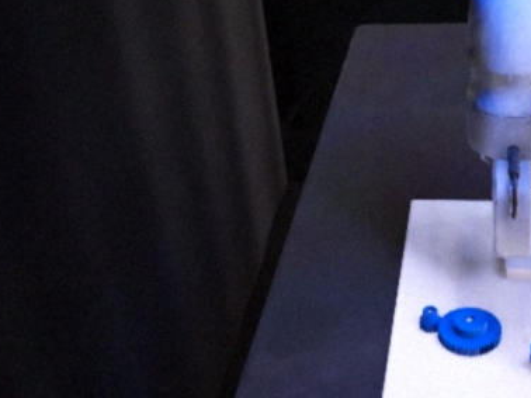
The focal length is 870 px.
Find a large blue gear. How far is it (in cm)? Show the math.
Pixel: (465, 334)
Endpoints: (438, 331), (501, 331)
Size in the image = 501 - 438 = 63 px
True size ~ 6.0 cm
Distance from the camera = focal length * true size / size in the image = 870 * 6.0 / 63 = 82.9 cm
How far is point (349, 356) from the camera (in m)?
0.85
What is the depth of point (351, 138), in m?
1.23
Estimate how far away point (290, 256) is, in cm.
99.3
